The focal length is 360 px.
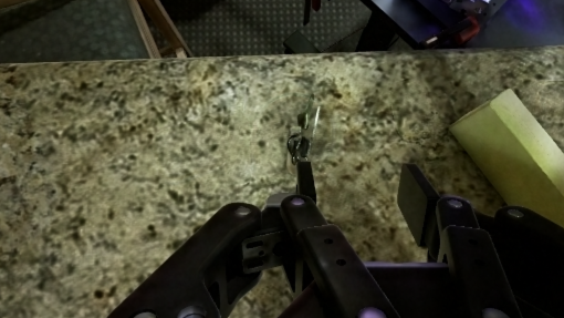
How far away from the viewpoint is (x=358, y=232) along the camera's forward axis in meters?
0.30

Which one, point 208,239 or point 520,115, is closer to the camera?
point 208,239

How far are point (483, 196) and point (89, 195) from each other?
0.34 meters

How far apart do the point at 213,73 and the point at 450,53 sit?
0.22 meters

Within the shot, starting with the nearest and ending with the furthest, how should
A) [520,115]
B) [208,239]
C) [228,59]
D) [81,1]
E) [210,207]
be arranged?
1. [208,239]
2. [520,115]
3. [210,207]
4. [228,59]
5. [81,1]

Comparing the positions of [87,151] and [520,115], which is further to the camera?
[87,151]

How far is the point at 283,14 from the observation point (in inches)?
54.96

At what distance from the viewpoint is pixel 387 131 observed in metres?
0.32

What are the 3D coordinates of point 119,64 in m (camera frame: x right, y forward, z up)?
(-0.143, 0.336, 0.084)

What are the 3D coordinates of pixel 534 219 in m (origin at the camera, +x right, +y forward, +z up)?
(0.082, 0.113, -0.020)

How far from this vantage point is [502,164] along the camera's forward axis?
0.913 feet

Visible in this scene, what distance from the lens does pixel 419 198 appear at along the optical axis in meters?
0.14

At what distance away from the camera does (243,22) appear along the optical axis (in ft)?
4.57

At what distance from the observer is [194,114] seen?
32.5 centimetres

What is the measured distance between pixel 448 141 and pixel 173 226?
25.0cm

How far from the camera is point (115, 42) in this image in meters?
0.70

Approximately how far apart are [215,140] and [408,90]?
180mm
